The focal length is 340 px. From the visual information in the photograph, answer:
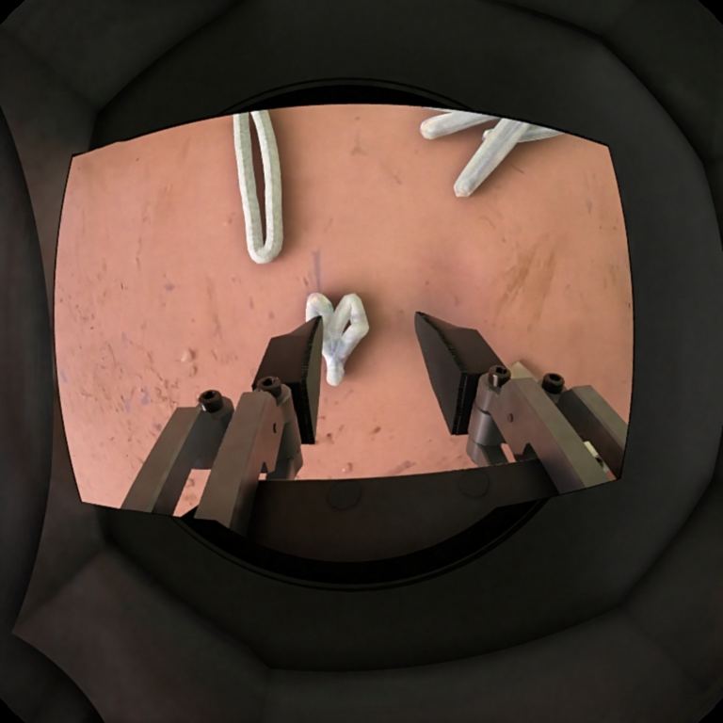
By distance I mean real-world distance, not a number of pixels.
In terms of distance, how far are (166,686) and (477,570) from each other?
1.6 cm

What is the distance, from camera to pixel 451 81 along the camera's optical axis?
0.012m

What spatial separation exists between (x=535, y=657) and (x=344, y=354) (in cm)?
14.2

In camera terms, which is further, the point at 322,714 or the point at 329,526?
the point at 329,526

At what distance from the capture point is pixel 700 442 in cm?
1.4

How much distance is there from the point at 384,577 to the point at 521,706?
1.1cm

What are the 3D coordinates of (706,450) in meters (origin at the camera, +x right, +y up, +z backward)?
(0.024, -0.006, -0.014)

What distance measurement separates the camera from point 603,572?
0.015 m

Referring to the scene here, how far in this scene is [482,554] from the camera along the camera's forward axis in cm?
1.4

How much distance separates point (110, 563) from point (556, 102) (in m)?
0.034

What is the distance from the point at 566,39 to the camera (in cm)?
1.2

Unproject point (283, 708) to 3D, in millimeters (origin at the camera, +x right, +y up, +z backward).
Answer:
(-4, -18, -11)

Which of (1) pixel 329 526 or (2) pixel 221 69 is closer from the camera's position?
(2) pixel 221 69

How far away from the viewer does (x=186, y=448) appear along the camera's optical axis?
50 millimetres

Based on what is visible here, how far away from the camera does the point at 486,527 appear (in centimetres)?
1.5

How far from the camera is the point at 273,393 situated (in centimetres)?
7.0

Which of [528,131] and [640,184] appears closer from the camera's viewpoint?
[640,184]

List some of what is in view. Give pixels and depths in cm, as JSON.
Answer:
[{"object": "white fuzzy stem", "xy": [502, 135], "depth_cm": 12.5}]
